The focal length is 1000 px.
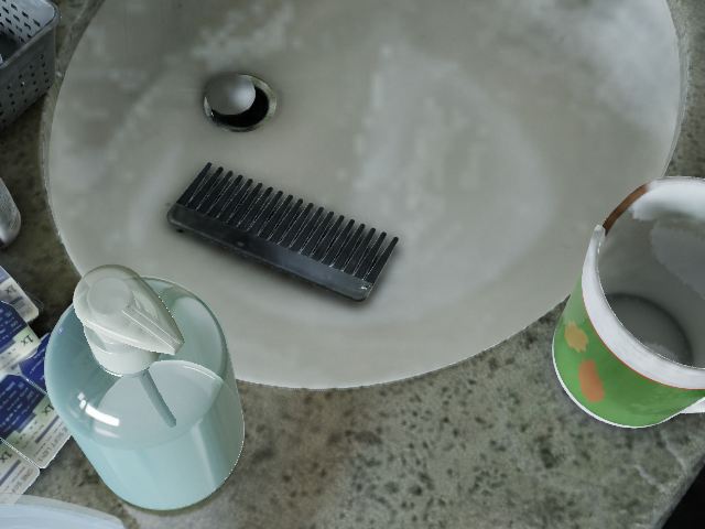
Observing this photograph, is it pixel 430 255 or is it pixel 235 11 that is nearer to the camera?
pixel 430 255

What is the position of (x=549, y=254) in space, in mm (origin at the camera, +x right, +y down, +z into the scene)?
(129, -7, 657)

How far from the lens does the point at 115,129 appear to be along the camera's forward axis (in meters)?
0.70

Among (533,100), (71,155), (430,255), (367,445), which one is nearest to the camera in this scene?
(367,445)

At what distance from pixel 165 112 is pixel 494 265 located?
266mm

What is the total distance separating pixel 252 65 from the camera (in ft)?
2.53

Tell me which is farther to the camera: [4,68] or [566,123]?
[566,123]

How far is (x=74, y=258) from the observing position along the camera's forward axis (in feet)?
1.93

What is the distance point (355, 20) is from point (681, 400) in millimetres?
440

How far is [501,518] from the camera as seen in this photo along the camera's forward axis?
48.4 cm

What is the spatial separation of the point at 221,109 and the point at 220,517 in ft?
1.17

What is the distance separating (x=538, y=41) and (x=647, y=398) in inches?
14.34

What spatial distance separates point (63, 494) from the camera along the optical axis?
479mm

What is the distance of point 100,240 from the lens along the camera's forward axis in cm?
65.7

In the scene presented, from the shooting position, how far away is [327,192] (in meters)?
0.72

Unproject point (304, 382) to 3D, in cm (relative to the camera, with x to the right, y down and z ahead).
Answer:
(-2.8, 6.9, 58.5)

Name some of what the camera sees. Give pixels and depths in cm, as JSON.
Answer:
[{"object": "soap dispenser", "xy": [159, 445], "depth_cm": 37.9}, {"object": "black comb", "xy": [283, 256], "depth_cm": 67.4}, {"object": "basin stopper", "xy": [232, 96], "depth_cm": 74.9}]

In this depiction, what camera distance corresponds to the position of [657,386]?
0.43 metres
